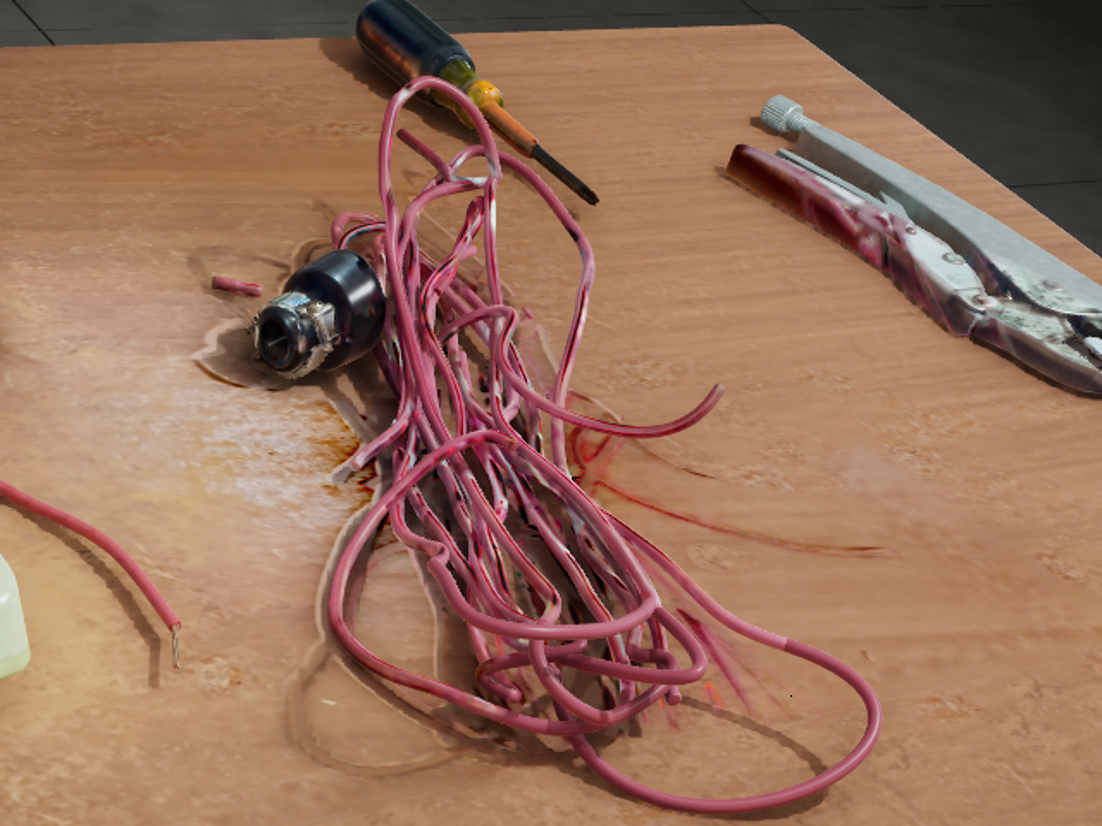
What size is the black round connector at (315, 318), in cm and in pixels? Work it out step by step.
Real size ≈ 4.2 cm
Endpoints: (256, 348), (382, 285)
Size in pixels = √((382 - 256)² + (348 - 285)²) = 141 px
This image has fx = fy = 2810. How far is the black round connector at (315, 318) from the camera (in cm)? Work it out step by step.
Distance from the camera = focal length · real size / size in pixels = 2810 · 4.2 / 141 = 83.7 cm
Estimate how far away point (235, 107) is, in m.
1.014
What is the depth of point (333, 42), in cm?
108.6
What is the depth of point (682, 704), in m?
0.747
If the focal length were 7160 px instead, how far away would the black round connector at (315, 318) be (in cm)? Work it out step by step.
Distance from the camera = focal length · real size / size in pixels = 7160 · 4.2 / 141 = 213.3 cm
